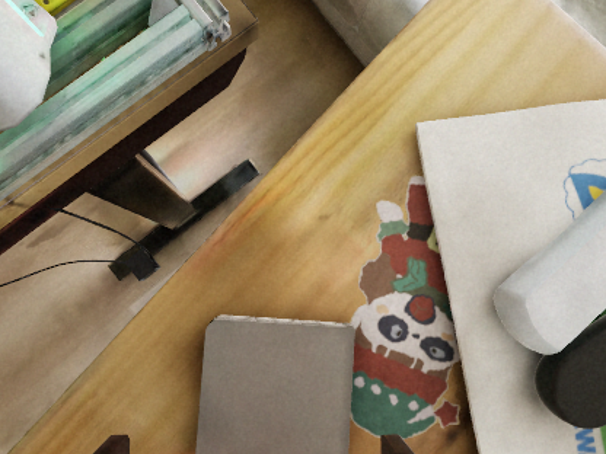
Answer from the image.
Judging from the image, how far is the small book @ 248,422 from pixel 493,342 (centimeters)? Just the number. 12.6
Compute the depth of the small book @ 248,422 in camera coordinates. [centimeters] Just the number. 12.5
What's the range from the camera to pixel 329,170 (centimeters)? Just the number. 16.4
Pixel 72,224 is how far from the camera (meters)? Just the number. 0.994
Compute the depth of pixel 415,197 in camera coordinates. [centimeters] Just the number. 16.9
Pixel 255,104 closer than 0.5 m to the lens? nope
